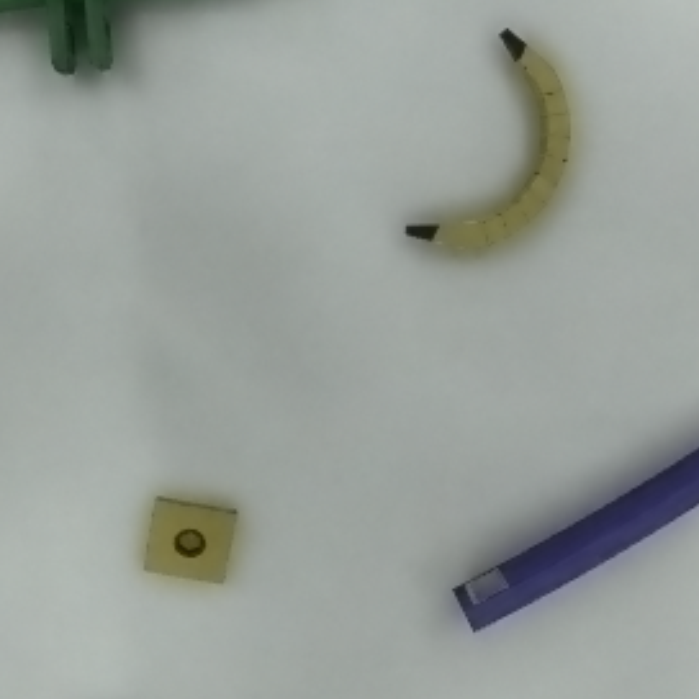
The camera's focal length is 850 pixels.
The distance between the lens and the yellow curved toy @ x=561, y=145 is 10 in.
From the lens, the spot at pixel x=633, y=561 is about 12 in away.
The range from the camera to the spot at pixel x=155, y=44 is 10 in.
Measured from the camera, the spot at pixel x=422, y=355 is 11 in away.
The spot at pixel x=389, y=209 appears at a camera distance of 11 in.
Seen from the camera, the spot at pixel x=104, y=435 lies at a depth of 11 in.
